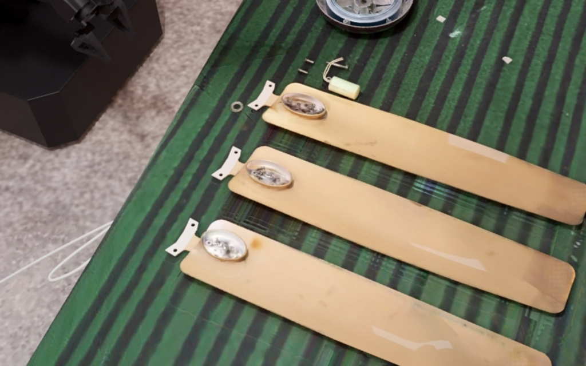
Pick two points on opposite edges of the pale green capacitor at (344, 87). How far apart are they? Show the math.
Real span ≈ 5.8 cm
Opposite edges: (330, 82), (358, 93)
Span in pixels = √((358 − 330)² + (93 − 82)²) = 30 px
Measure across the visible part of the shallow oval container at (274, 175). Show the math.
Real span ≈ 8.8 cm
Opposite edges: (245, 166), (291, 181)
Span in pixels = √((291 − 245)² + (181 − 166)²) = 48 px
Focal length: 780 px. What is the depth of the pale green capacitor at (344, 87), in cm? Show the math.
Distance = focal length × real span ÷ span in pixels = 780 × 5.8 ÷ 30 = 150.8 cm
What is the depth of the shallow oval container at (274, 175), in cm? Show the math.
Distance = focal length × real span ÷ span in pixels = 780 × 8.8 ÷ 48 = 143.0 cm
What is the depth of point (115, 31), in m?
2.275
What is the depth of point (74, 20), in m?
2.283
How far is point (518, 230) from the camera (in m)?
1.292
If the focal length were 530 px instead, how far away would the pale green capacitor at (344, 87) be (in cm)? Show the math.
Distance = focal length × real span ÷ span in pixels = 530 × 5.8 ÷ 30 = 102.5 cm
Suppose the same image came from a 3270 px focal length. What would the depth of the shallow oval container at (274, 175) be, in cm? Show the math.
Distance = focal length × real span ÷ span in pixels = 3270 × 8.8 ÷ 48 = 599.5 cm
